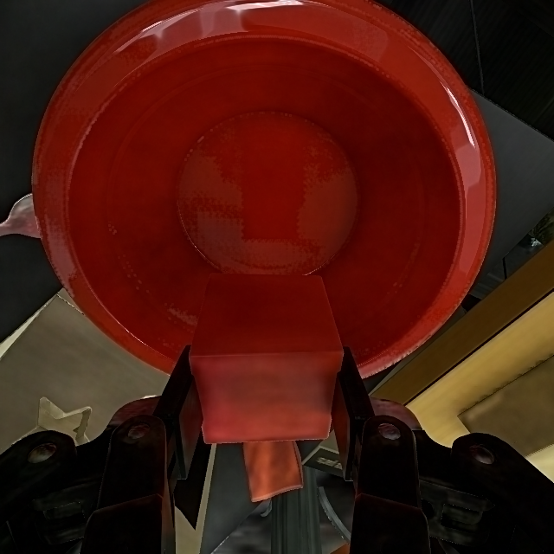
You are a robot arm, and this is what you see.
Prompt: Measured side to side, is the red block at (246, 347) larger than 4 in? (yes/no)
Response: no

